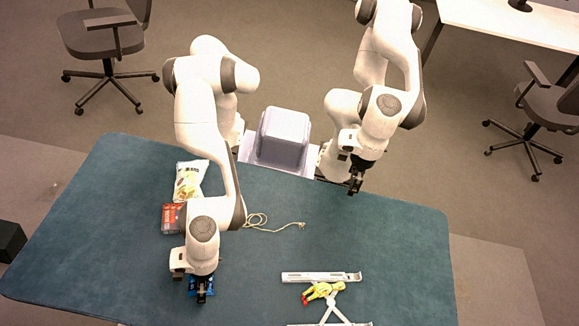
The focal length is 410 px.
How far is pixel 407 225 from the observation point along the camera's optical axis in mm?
1590

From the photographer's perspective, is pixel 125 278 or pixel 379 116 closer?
pixel 379 116

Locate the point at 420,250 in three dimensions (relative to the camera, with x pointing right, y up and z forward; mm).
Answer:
(487, -324, 1522)

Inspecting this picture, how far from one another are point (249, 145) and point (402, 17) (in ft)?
3.986

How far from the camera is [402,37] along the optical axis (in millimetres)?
1175

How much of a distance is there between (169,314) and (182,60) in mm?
734

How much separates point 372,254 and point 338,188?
30.7 centimetres

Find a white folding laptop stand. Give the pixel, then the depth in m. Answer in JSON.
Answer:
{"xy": [311, 276], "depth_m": 1.355}

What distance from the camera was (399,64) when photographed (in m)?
1.213

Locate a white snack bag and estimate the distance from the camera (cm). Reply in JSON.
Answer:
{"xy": [183, 192], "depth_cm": 147.5}

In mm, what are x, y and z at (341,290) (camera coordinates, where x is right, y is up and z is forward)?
(171, -420, 1359)

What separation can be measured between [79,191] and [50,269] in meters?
0.296

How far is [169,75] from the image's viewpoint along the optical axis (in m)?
1.109

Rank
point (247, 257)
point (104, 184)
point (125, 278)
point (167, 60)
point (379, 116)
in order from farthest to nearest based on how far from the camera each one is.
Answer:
point (104, 184) > point (247, 257) > point (125, 278) > point (167, 60) > point (379, 116)

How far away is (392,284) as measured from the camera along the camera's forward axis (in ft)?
4.609

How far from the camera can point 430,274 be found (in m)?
1.460

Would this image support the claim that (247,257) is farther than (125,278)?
Yes

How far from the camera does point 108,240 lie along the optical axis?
1333 millimetres

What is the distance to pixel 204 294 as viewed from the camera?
1.158m
